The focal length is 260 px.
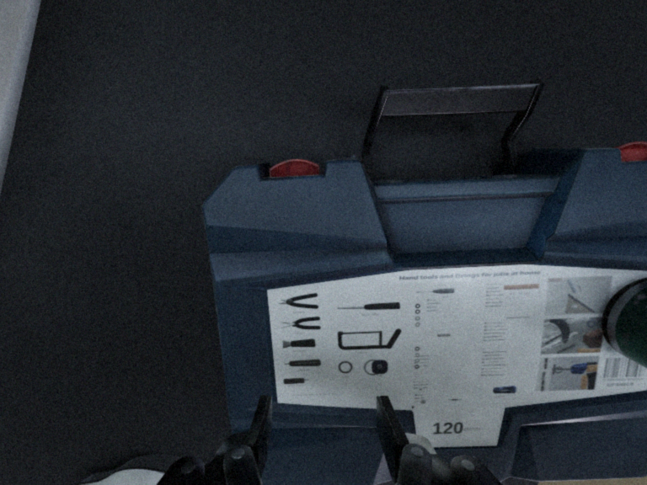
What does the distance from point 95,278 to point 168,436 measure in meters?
0.21

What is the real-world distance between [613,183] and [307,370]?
249 millimetres

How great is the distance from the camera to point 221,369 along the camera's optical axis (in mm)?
299

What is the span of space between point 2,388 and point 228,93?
425 mm

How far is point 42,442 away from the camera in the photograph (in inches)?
12.18

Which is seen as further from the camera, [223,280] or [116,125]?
[116,125]

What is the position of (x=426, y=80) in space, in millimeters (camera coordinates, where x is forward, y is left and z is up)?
(251, -96, 152)

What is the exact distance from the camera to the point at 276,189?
0.583 ft

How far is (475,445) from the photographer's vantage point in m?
0.22

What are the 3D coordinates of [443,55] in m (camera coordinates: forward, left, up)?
(0.247, -0.110, 0.172)

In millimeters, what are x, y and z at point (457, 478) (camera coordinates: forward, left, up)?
(105, -52, -93)

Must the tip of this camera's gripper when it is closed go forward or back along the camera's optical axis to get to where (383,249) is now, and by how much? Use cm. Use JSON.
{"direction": "forward", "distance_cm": 2.6}

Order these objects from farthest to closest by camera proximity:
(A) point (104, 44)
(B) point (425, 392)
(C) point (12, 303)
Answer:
(C) point (12, 303) → (A) point (104, 44) → (B) point (425, 392)

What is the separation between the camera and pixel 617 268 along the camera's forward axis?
0.20m

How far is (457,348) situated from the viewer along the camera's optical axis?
0.667 ft

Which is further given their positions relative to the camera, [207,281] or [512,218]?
[207,281]

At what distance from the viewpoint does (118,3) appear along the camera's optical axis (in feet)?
0.76

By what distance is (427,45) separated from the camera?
245 mm

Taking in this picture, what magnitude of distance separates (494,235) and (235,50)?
0.894 ft

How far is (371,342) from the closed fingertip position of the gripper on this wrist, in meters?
0.06

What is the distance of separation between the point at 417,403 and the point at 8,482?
1.688ft

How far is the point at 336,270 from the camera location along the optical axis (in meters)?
0.19

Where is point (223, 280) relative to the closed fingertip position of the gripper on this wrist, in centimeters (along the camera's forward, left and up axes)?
(2.3, 7.2, 7.4)

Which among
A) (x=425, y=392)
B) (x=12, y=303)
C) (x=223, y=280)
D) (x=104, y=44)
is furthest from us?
(x=12, y=303)

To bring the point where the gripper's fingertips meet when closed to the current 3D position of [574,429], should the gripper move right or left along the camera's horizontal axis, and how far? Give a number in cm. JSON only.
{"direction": "right", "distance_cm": 20.1}

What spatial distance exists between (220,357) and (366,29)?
1.197 ft

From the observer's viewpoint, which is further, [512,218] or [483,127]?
[483,127]
